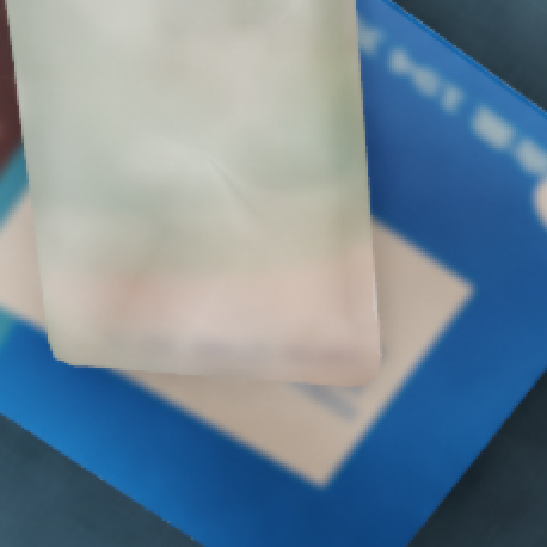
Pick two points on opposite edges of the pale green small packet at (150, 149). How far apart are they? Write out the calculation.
Actual span ≈ 5.6 cm
Opposite edges: (26, 158), (365, 134)
Span in pixels = √((365 − 26)² + (158 − 134)²) = 340 px
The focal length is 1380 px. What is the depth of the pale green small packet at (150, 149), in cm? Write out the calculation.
Distance from the camera = focal length × actual span / span in pixels = 1380 × 5.6 / 340 = 22.7 cm
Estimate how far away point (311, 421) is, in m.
0.237
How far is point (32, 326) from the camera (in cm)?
23.3
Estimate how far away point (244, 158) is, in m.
0.224
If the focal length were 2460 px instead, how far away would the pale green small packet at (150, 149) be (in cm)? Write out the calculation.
Distance from the camera = focal length × actual span / span in pixels = 2460 × 5.6 / 340 = 40.5 cm
